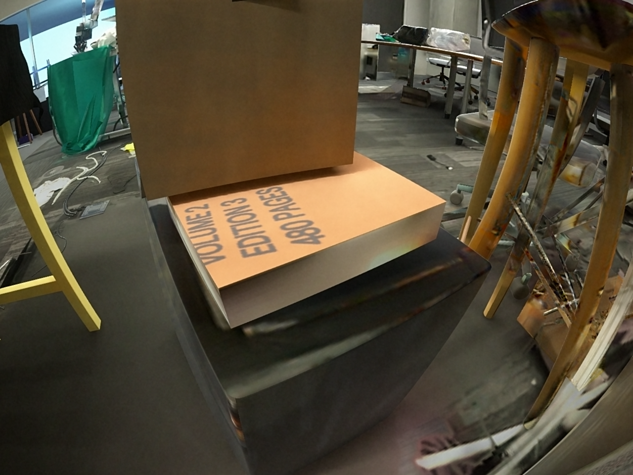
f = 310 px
> State how much farther from the camera the spot at [600, 287] is than the stool @ [544, 34]. Measure in metres. A rough figure will do.
0.10 metres
> Compare the spot at [600, 44] with the cream ridged strip @ [605, 339]: which one is closer to the camera?
the spot at [600, 44]
> What's the depth of the spot at [211, 14] in this frame? Measure in metres. A rough figure will do.
0.20 metres
